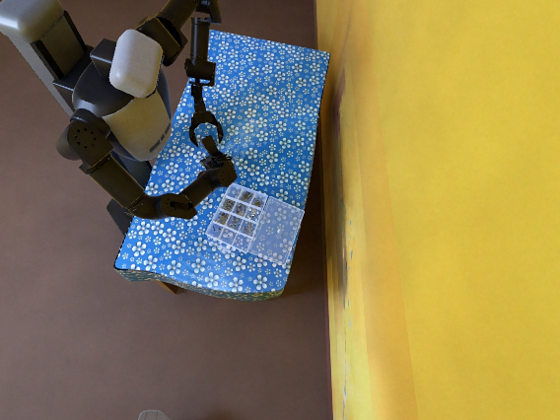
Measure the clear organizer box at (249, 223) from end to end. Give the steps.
Actual size ≈ 36.8 cm
Edges: (216, 211), (294, 239)
Apparent size = √((294 - 216)² + (239 - 211)²) = 83 px
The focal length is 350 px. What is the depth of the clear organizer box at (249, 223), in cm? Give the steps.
Depth = focal length × actual size / apparent size = 350 × 36.8 / 83 = 155.2 cm
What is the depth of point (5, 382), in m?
1.873
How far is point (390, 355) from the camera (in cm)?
101.4
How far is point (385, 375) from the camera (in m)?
1.049
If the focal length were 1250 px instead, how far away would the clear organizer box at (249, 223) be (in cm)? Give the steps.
Depth = focal length × actual size / apparent size = 1250 × 36.8 / 83 = 554.2 cm
